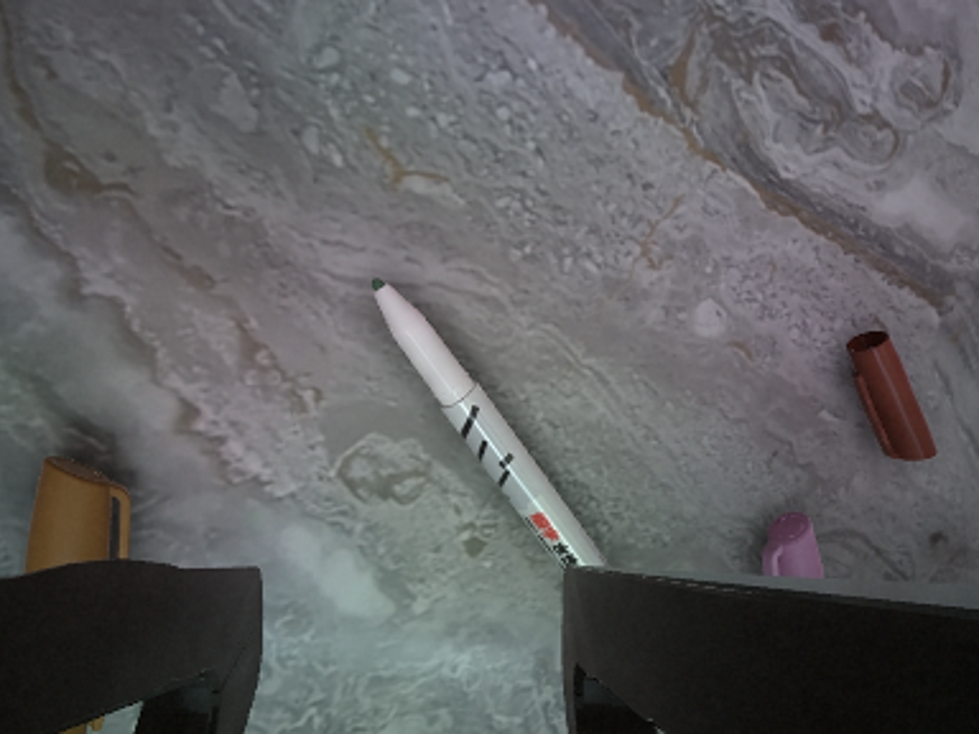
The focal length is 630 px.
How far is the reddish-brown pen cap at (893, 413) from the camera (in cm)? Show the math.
Actual size ≈ 4.0 cm
Edges: (861, 334), (913, 460)
Apparent size = √((913 − 861)² + (460 − 334)²) = 136 px
Depth = focal length × actual size ÷ apparent size = 630 × 4.0 ÷ 136 = 18.5 cm
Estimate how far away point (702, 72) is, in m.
0.157
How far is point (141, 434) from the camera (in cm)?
12.7
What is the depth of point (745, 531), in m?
0.179
